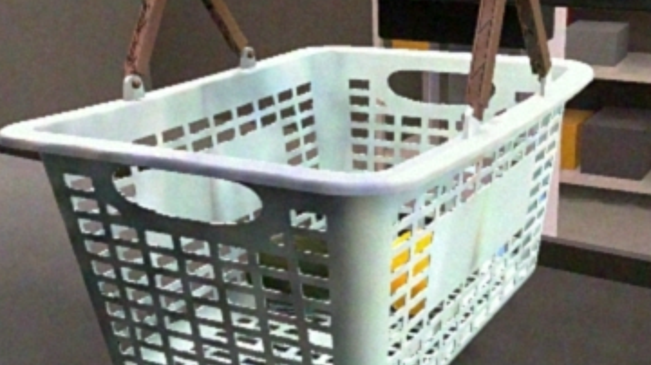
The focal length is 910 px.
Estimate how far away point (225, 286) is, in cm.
56.6
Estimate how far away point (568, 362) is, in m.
0.784
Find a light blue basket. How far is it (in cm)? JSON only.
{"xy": [250, 165], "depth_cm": 49.9}
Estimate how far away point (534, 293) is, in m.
0.914
